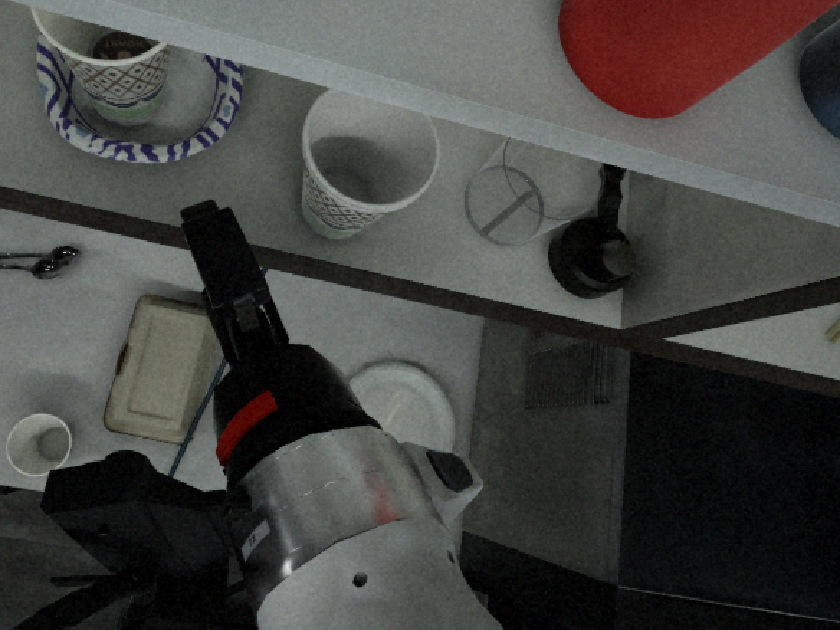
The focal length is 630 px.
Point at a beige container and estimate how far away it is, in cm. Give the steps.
Position in the image: (154, 396)
Endpoints: (145, 440), (180, 300)
Apparent size = √((180 - 145)² + (440 - 300)²) = 144 px
True size ≈ 23.3 cm
Distance from the camera = focal length · true size / apparent size = 630 · 23.3 / 144 = 101.9 cm
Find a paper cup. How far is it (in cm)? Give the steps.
Position in the image: (28, 445)
Endpoints: (17, 423), (60, 465)
Apparent size = √((60 - 17)² + (465 - 423)²) = 60 px
True size ≈ 9.4 cm
Distance from the camera = focal length · true size / apparent size = 630 · 9.4 / 60 = 98.7 cm
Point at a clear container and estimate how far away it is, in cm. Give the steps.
Position in the image: (502, 199)
Endpoints: (469, 181), (586, 213)
Apparent size = √((586 - 469)² + (213 - 181)²) = 121 px
True size ≈ 9.9 cm
Distance from the camera = focal length · true size / apparent size = 630 · 9.9 / 121 = 51.5 cm
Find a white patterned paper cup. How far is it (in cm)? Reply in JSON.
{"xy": [343, 213], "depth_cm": 42.6}
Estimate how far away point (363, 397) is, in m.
1.155
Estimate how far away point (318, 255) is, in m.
0.505
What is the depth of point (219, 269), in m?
0.299
